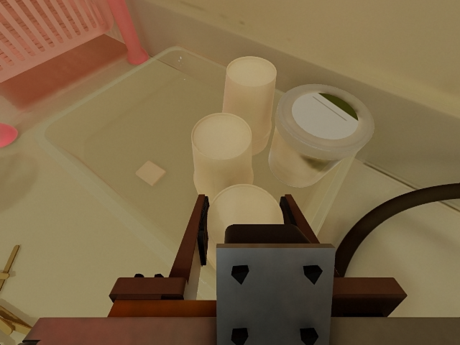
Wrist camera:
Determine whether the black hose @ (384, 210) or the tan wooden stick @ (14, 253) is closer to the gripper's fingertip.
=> The black hose.
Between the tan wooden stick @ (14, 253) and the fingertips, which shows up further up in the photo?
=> The fingertips.
